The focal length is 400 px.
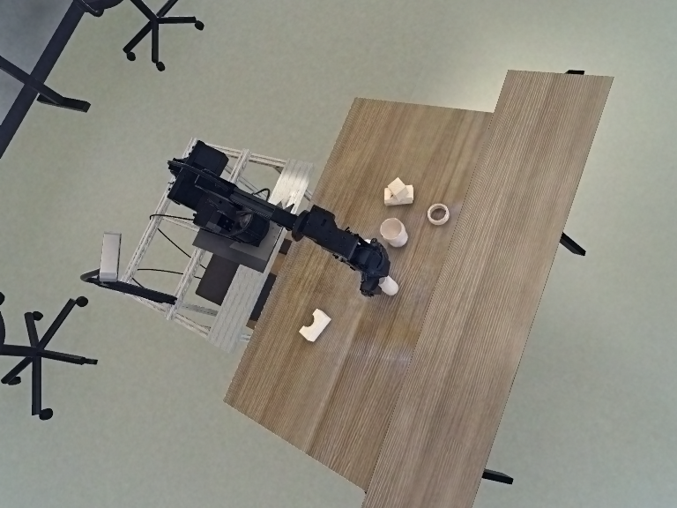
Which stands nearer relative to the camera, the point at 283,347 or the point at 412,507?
the point at 412,507

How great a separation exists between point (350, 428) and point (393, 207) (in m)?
0.463

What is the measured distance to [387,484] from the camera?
0.593m

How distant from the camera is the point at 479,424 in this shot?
57.0cm

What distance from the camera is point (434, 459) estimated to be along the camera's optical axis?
579 millimetres

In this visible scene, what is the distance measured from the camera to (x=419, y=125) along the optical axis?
0.913 meters

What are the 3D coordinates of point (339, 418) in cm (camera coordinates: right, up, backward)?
(0.3, -32.4, -78.3)

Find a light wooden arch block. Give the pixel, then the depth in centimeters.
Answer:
(316, 327), 82.6 centimeters

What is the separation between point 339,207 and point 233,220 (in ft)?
0.806

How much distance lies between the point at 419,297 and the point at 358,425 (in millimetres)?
274

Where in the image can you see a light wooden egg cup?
(388, 227)

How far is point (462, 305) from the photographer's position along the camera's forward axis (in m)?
0.628

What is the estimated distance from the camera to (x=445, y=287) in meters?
0.647

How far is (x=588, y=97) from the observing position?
0.651m

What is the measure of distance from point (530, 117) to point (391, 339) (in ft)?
1.555

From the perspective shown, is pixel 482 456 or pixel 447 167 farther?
pixel 447 167

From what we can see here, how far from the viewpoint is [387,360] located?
781mm

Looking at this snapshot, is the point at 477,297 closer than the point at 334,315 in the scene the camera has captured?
Yes

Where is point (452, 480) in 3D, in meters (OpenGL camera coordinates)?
(0.162, -0.320, -0.563)
